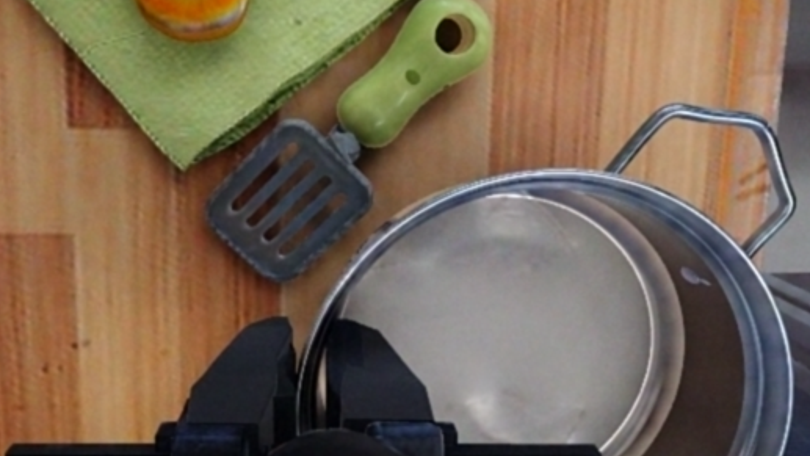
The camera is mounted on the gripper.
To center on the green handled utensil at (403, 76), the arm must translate right.
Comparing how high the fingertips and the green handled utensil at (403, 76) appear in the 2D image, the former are lower.
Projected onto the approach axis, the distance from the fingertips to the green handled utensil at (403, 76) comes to 3 cm.
